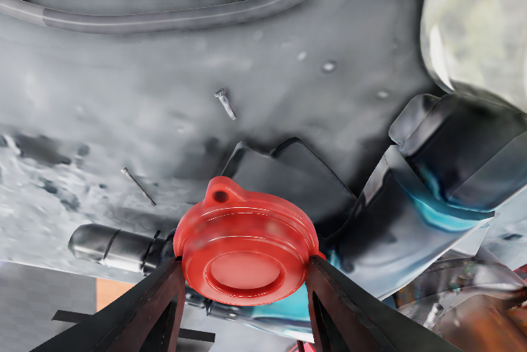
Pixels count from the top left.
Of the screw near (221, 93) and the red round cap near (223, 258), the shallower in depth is the red round cap.
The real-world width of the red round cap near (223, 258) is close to 5.2 cm.
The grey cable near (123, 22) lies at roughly 10.5 cm from the camera.
